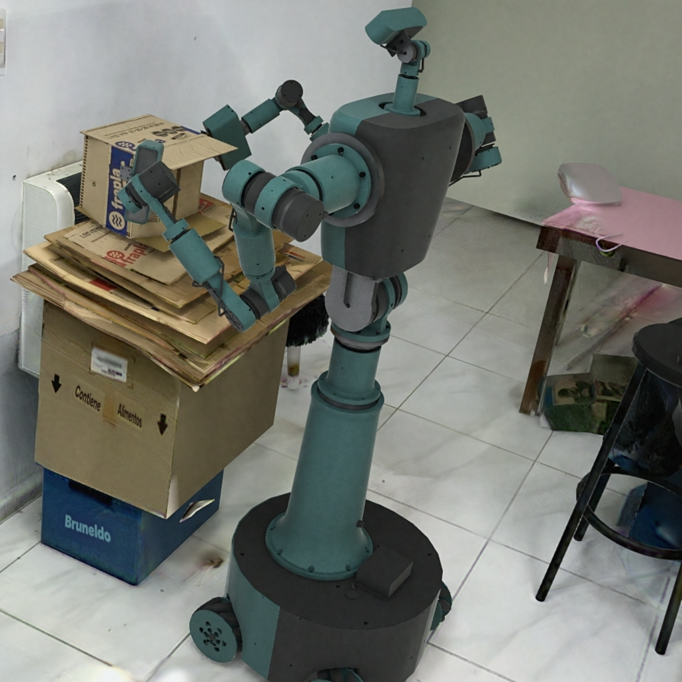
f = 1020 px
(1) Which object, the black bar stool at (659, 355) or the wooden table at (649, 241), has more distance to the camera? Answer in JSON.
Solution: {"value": "wooden table"}
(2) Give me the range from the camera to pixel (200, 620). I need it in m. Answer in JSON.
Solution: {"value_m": 2.32}
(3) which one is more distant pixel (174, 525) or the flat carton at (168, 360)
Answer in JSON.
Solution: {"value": "pixel (174, 525)"}
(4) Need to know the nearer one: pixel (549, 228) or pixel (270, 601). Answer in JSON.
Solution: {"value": "pixel (270, 601)"}
